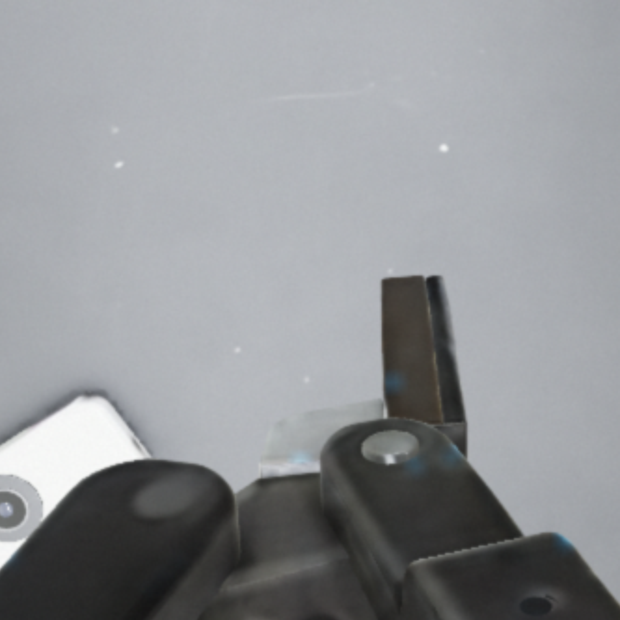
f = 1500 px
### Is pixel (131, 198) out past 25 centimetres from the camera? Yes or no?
yes

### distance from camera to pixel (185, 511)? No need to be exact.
about 12 centimetres

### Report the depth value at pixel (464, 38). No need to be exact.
about 54 centimetres

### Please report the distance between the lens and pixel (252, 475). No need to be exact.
about 60 centimetres

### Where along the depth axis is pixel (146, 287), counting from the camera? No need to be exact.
about 57 centimetres

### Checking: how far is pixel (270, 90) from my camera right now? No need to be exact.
about 55 centimetres

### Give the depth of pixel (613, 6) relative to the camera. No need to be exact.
about 53 centimetres

